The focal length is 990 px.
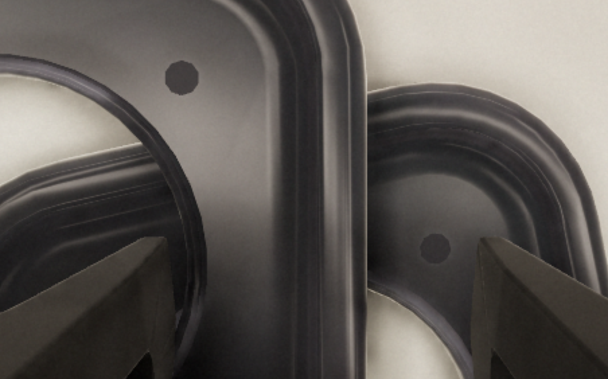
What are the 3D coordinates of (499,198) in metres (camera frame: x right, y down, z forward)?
(0.026, 0.001, 0.131)

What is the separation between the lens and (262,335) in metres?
0.120

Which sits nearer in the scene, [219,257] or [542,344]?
[542,344]

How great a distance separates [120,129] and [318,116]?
0.099 feet

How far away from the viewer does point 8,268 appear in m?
0.126

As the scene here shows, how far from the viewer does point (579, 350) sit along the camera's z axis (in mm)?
71

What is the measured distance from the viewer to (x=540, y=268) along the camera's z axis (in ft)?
0.315

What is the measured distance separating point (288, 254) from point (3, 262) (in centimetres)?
3.6

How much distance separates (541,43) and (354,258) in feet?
0.141

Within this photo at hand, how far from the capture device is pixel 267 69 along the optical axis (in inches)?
4.71

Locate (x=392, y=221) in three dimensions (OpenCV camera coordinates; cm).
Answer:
(1.2, 0.4, 13.1)

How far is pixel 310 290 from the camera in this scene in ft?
0.384

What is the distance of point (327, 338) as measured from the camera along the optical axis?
0.378ft

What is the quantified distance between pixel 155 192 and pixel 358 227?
0.027 meters

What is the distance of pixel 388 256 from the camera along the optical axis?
131 millimetres

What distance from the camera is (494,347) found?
0.101m

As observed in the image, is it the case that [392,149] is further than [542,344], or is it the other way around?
[392,149]

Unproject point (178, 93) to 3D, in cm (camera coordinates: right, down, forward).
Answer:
(-1.5, -1.1, 12.0)

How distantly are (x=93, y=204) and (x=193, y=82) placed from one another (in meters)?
0.020

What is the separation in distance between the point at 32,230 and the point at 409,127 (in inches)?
1.93
